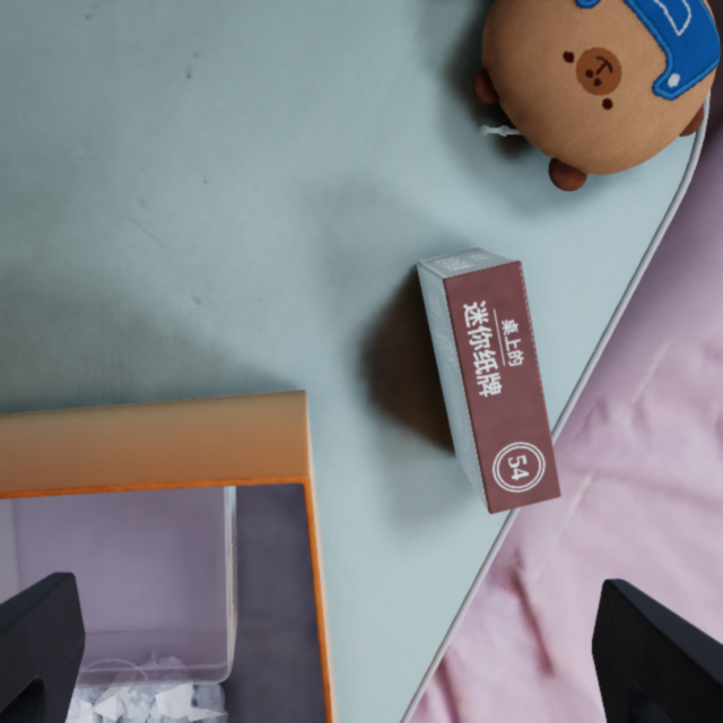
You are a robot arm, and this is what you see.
* **depth at the maroon card box located at 477,342:** 18 cm
* **nearer to lens (the point at 719,630 / the point at 316,114):** the point at 316,114
* **camera depth of the point at 408,475:** 23 cm
